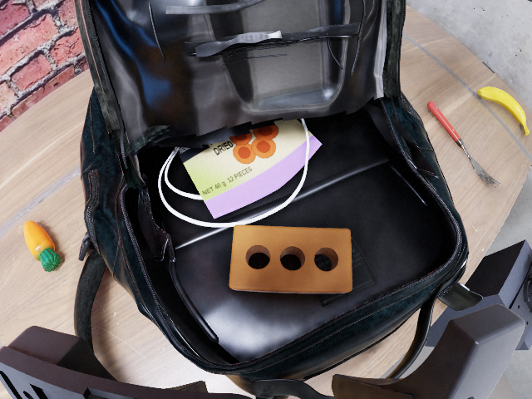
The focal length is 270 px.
Should the hand be moved left or right to match up with the toy carrot? Reply in plain English. -> Hmm, left.
Give me the side offset to the white cable, measured from the fingertips. Give it in centimeters. Reply in plain English. -> Roughly 8.0 cm left for the white cable.
Work out how much the end effector should move sideways and vertically to point at the spot at pixel column 197, row 82. Give it in centimeters. Reply in plain English. -> Go 5.0 cm left and 18.1 cm up.
Is the separation between the orange brick block and the tool tip below 23 cm? -> Yes
Horizontal alignment with the spot at pixel column 219, row 212 requires moving which way, left or right? Reply in plain English. -> Left.
What is the current distance between the fingertips and the spot at pixel column 396, row 129? Give it in centimeters. Reply in plain English. -> Distance is 26.9 cm.
Need depth of the white cable from the camera. Give it in centimeters. Reply in plain English. -> That's 26.1 cm.
